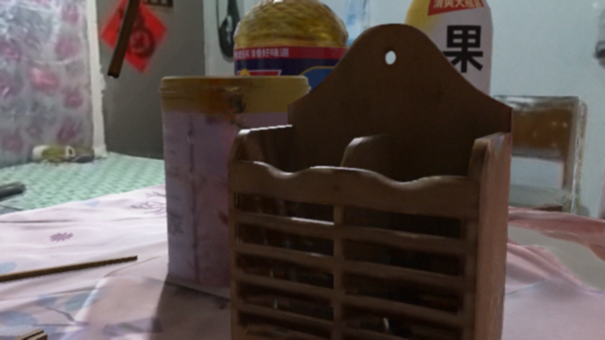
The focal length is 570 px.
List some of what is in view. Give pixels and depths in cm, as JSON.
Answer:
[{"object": "brown wooden chopstick holder", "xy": [380, 221], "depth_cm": 32.8}, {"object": "dark brown chopstick", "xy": [114, 61], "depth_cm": 30.3}]

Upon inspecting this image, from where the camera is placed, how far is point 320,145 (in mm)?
359

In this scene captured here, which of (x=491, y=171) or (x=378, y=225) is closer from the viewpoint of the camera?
(x=491, y=171)

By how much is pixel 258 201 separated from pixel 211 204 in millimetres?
128

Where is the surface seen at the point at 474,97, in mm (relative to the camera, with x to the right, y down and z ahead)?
(93, -39, 308)

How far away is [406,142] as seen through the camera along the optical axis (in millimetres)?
330

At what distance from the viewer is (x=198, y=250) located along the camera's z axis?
0.464 m

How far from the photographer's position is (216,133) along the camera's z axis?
0.444 meters

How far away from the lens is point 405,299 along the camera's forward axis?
13.50 inches

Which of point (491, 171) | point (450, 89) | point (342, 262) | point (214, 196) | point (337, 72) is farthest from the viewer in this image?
point (214, 196)

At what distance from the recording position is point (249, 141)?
32.3cm

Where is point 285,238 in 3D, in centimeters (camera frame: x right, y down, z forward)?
(-1.1, 4.4, 36.4)

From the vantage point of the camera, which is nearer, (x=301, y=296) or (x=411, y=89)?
(x=301, y=296)

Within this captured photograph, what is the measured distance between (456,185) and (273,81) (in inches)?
8.99

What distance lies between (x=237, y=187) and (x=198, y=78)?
15.6cm

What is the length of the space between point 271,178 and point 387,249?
0.088m

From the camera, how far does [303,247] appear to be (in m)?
0.375

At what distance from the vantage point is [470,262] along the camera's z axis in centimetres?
25.4
